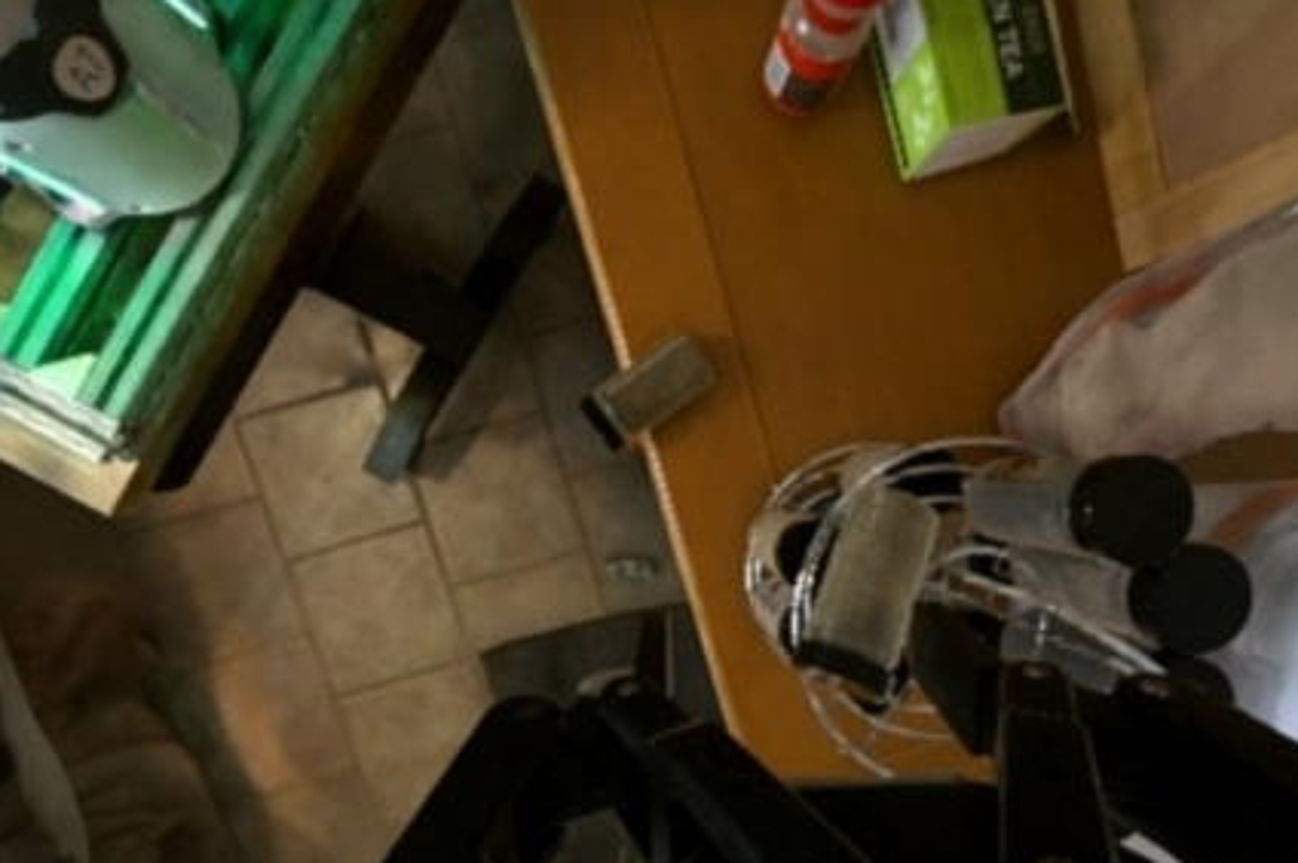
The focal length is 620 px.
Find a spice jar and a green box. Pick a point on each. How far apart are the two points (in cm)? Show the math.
Spice jar: pixel (858, 567), depth ≈ 27.6 cm
Green box: pixel (971, 50), depth ≈ 38.2 cm
Gap across the image ≈ 32.6 cm
Depth gap = 38.2 − 27.6 = 10.6 cm
Distance = √(gap across the image² + depth gap²) = √(32.6² + 10.6²) = 34.3 cm
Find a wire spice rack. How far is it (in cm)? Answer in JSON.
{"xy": [821, 503], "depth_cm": 46.4}
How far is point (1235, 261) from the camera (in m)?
0.274
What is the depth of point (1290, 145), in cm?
34.9
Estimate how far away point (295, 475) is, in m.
1.294
